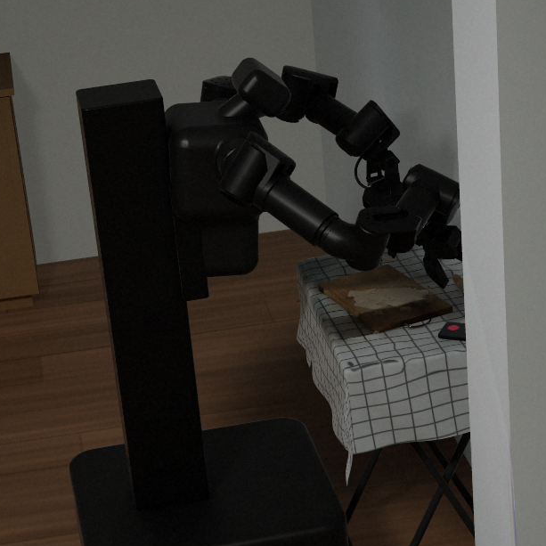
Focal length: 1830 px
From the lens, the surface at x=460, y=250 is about 4.12 m away.
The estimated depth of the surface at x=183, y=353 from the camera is 4.23 m.
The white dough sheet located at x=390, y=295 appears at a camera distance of 4.34 m.
